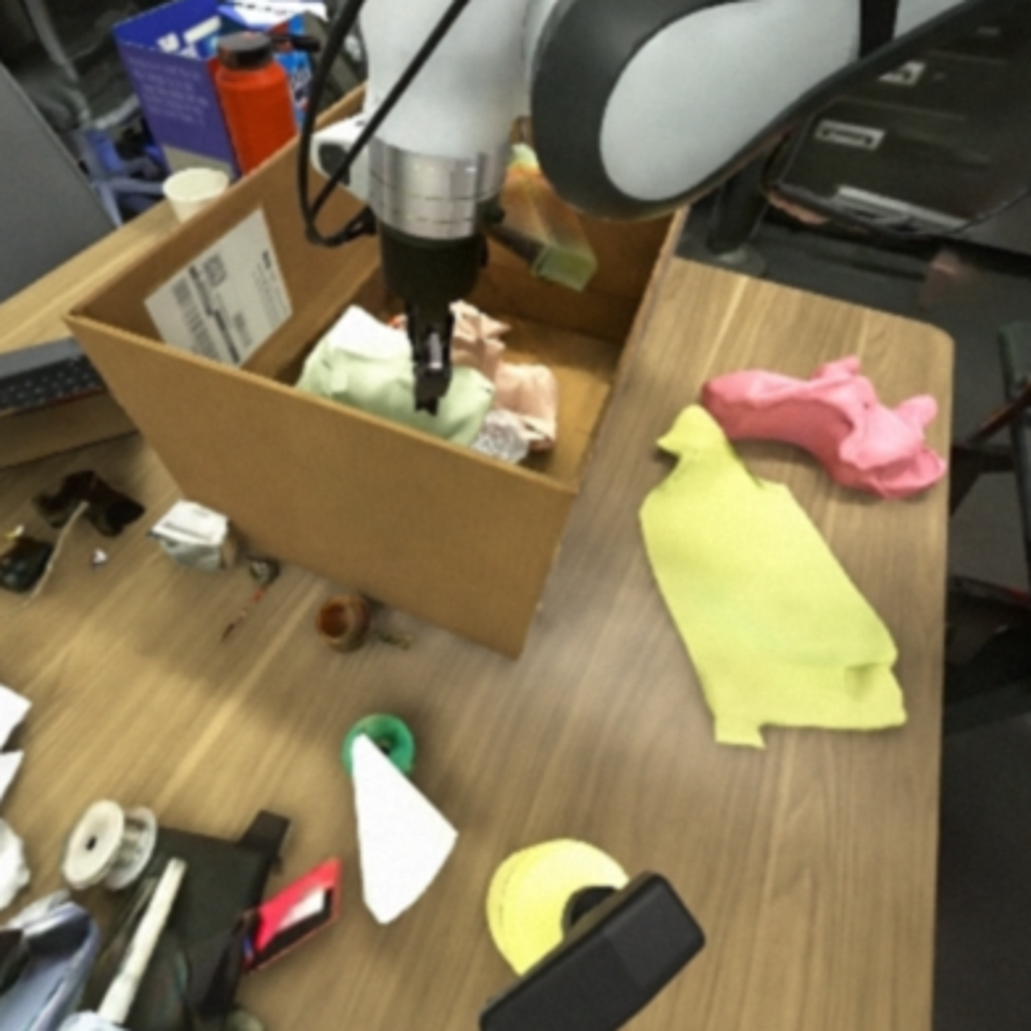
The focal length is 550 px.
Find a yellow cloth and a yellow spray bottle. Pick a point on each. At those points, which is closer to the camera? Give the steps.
Yellow cloth: pixel (777, 585), depth ~ 53.7 cm
Yellow spray bottle: pixel (611, 966), depth ~ 18.6 cm
Comparison: 18.6 < 53.7
Answer: yellow spray bottle
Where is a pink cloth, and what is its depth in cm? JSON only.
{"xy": [858, 448], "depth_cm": 56.4}
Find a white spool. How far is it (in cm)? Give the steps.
Position in the image: (114, 856)
Opposite edges: (107, 802), (107, 888)
Apparent size = 888 - 802 = 86 px
Actual size ~ 6.4 cm
Distance from the camera = focal length * actual size / apparent size = 550 * 6.4 / 86 = 40.9 cm
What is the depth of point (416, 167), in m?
0.305
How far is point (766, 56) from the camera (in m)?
0.203
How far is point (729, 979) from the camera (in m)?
0.378
